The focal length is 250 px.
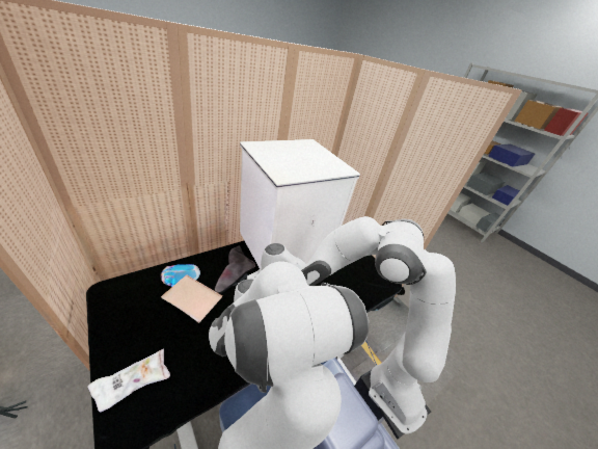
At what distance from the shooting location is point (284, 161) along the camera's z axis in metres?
1.08

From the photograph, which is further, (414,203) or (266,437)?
(414,203)

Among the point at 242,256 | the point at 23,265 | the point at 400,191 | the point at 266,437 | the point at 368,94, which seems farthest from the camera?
the point at 400,191

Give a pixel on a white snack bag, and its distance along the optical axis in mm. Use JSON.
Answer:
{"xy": [117, 389], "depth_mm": 823}

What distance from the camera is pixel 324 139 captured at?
5.535ft

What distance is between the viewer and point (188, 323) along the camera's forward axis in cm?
105.6

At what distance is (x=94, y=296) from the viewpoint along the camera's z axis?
3.558 ft

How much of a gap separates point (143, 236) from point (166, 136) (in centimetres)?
57.9

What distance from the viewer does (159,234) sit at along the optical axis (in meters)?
1.42

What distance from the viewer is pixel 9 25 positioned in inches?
31.18

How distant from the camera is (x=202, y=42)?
99.8 centimetres

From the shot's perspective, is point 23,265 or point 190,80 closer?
point 23,265

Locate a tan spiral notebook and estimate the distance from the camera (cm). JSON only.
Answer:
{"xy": [183, 292], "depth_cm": 114.1}

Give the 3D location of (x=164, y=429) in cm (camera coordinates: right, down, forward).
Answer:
(-40.9, 62.6, 78.3)

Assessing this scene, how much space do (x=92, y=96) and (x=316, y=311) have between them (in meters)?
1.17

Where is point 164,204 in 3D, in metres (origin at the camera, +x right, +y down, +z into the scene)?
(-0.692, -0.106, 1.325)

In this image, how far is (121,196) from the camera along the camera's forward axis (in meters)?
1.23

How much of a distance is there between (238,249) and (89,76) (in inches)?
36.52

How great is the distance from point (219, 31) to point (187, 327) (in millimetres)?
1186
